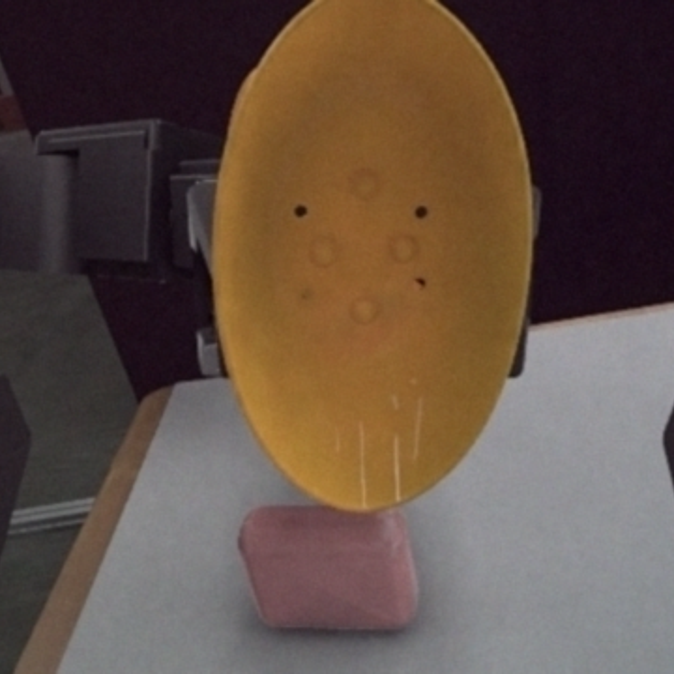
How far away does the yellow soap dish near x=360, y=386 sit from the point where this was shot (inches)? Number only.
8.1
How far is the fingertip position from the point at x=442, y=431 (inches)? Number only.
3.6
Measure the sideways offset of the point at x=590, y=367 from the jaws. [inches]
6.4 to the right
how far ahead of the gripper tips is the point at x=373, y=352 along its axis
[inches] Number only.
3.2
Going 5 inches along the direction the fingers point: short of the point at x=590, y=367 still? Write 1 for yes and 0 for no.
1
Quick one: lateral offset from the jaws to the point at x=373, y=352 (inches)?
0.2 to the right
